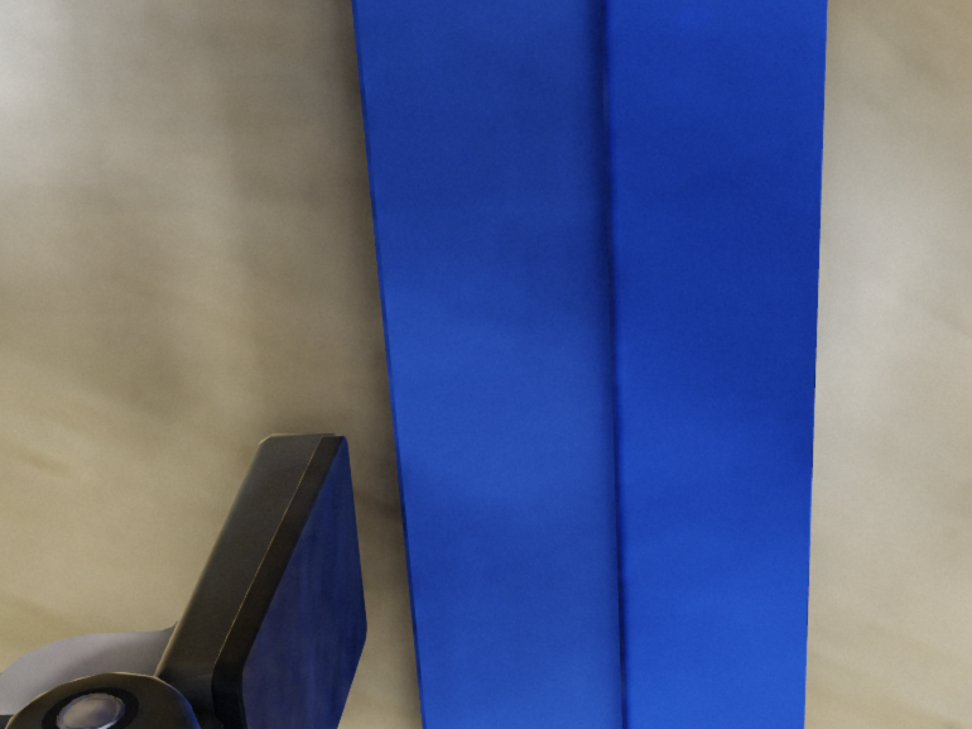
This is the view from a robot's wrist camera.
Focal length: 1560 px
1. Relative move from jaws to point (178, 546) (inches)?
left 2.3; down 0.5; forward 0.6
